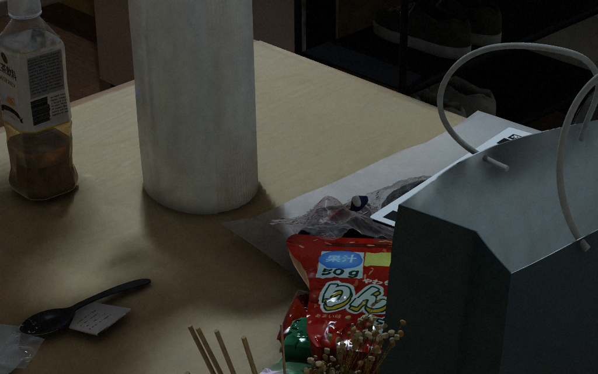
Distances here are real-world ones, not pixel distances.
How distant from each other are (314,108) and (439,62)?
46.77 inches

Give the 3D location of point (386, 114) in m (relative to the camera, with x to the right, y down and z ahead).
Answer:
(0.102, -0.084, 1.523)

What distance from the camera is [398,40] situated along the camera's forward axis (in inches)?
108.97

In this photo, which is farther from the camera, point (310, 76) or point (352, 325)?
point (310, 76)

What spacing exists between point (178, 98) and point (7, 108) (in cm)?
18.4

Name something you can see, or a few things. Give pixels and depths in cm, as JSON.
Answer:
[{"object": "white paper towel roll", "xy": [188, 79], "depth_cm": 125.2}, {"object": "black plastic spoon", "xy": [56, 319], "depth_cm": 114.3}, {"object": "clear bottle", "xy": [30, 141], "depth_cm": 130.7}, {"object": "reed diffuser", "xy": [368, 333], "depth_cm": 72.1}]

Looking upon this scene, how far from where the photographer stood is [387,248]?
1137 millimetres

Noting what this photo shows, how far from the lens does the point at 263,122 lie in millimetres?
1508

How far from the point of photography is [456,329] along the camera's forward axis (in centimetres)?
79.3

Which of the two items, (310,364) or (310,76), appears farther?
(310,76)

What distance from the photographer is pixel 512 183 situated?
0.859 m

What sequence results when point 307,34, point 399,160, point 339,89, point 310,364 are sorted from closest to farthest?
point 310,364
point 399,160
point 339,89
point 307,34

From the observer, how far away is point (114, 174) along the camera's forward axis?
1.396 meters

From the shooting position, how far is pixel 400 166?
139.8 centimetres

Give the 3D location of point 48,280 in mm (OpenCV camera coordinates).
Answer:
(-231, 86, 1207)

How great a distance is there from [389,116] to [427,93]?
52.90 inches

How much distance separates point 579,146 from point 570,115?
15.2 centimetres

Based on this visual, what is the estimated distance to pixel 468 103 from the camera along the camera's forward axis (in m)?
2.835
